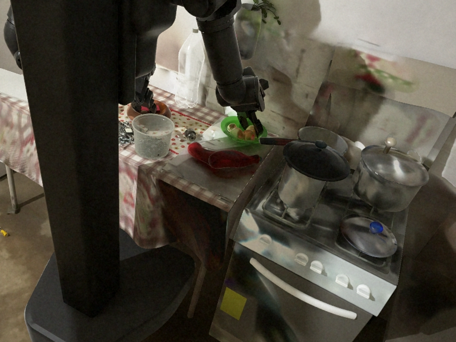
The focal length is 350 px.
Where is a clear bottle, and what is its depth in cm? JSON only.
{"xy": [193, 67], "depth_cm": 151.7}
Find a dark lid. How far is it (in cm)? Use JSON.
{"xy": [301, 159], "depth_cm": 104.4}
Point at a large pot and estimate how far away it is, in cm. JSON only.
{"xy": [370, 181], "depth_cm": 118.3}
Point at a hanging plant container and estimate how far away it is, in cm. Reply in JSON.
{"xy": [246, 21], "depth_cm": 131.2}
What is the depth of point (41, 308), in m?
1.31
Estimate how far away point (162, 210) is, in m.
1.34
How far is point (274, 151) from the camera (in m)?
1.64
